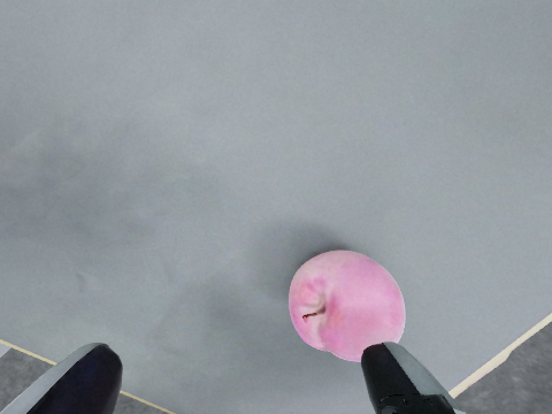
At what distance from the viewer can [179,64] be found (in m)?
0.15

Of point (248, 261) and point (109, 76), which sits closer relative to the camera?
point (109, 76)

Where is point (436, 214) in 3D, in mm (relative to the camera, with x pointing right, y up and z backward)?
(131, -6, -218)

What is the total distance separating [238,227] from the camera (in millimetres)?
198

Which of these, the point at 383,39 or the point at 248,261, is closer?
the point at 383,39

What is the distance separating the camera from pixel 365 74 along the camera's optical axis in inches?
6.91

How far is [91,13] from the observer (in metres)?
0.14

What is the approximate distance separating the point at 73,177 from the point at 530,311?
0.43 meters

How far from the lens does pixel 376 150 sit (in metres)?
0.19

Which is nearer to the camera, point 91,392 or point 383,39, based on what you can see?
point 91,392

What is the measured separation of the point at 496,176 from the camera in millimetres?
214

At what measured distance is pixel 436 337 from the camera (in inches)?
10.38

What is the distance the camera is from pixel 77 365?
7.2 cm

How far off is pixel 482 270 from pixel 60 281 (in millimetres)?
386

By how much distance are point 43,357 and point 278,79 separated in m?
0.35

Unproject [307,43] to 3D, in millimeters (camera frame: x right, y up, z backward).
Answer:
(19, 111, -164)

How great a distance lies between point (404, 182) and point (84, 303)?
304 millimetres
